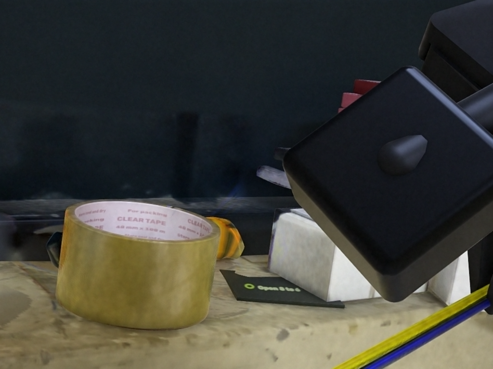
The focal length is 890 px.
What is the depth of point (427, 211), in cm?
19.7
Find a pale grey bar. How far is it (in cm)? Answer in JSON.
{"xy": [279, 179], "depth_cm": 67.8}
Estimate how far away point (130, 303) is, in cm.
47.0
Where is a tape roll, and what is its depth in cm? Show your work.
Pixel: (123, 251)
Opposite edges: (60, 254), (213, 276)
Size in the image = √((213 - 60)² + (276 - 254)²) = 155 px
Real size ≈ 8.5 cm
Depth = focal length × real size / size in the image = 890 × 8.5 / 155 = 48.8 cm
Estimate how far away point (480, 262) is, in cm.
30.2
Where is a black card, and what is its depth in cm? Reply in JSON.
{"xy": [257, 288], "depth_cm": 57.7}
